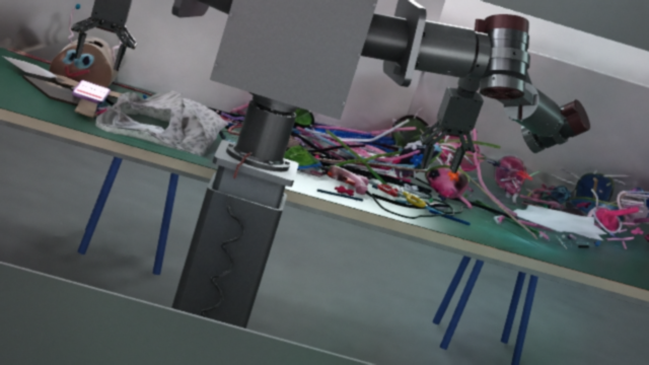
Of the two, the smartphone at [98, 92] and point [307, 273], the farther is point [307, 273].
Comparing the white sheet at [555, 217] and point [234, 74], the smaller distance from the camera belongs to point [234, 74].
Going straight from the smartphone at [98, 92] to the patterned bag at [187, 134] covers 0.29 m.
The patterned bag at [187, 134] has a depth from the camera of 3.99 m.
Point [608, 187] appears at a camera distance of 4.55 m.
